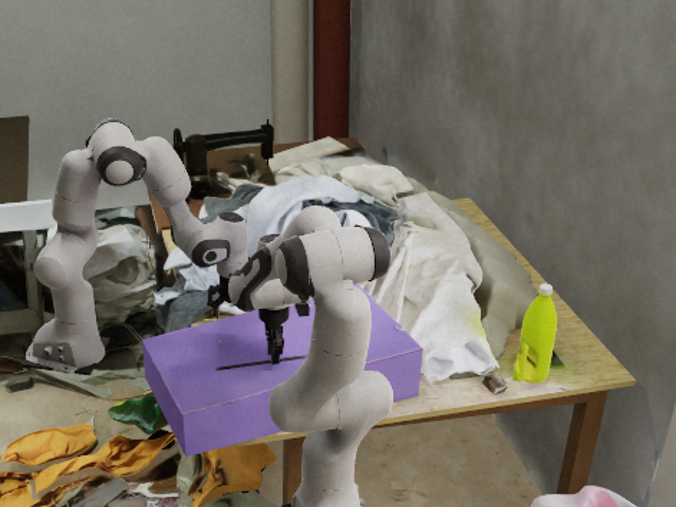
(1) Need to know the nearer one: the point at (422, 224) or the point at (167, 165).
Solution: The point at (167, 165)
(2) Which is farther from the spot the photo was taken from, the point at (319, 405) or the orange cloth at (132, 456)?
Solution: The orange cloth at (132, 456)
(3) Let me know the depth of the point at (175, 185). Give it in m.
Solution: 2.34 metres
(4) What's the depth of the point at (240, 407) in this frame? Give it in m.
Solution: 2.26 metres
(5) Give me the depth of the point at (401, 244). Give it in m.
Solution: 2.88 metres
